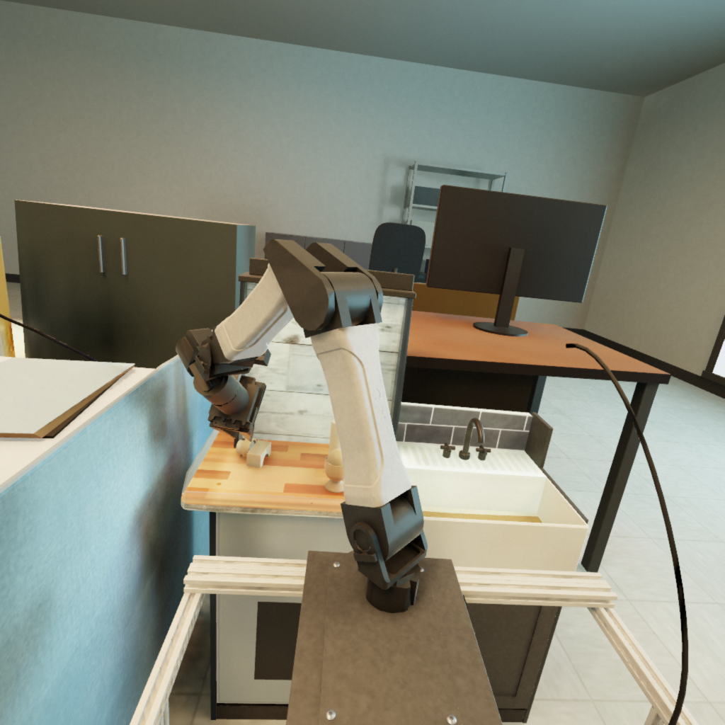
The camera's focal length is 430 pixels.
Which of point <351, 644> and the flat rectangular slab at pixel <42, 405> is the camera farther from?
flat rectangular slab at pixel <42, 405>
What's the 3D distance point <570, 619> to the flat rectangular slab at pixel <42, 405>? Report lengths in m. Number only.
1.418
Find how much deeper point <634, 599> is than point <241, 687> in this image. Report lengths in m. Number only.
0.475
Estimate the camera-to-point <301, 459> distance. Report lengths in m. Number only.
0.906
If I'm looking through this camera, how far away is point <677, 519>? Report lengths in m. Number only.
1.811
